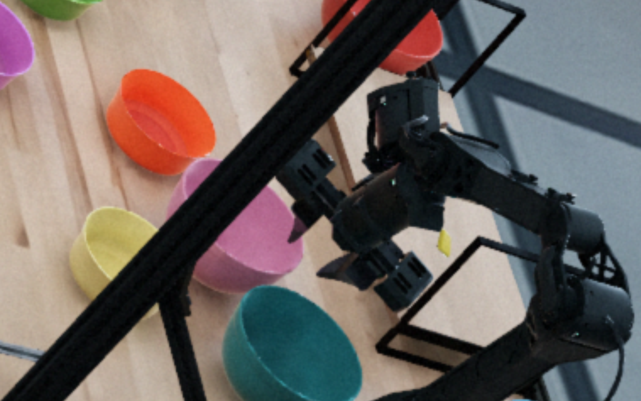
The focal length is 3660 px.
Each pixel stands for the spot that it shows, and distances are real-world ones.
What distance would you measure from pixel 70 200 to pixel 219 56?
15.61 inches

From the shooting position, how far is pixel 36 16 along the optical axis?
3772mm

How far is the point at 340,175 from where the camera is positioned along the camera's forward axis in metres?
3.931

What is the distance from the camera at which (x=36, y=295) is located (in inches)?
136.40

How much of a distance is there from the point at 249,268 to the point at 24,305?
0.820 feet

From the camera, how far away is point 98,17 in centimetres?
384.2

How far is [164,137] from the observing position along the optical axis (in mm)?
3765

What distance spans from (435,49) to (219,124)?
34.8 cm

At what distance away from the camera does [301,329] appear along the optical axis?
361.5cm

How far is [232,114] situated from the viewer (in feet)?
12.724

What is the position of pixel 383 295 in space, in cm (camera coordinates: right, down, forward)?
(6.1, 9.2, 355.3)

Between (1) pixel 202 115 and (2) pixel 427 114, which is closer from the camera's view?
(2) pixel 427 114

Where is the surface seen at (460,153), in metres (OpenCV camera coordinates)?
(0.130, -0.044, 3.389)

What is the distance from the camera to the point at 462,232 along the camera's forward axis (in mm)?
3916

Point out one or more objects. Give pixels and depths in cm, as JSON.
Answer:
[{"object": "small orange bowl", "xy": [151, 120], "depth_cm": 377.0}, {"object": "teal bowl", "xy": [308, 386], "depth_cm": 360.6}]

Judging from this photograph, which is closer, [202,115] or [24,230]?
[24,230]

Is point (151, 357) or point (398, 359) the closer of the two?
point (151, 357)

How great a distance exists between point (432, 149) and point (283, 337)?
1.017ft
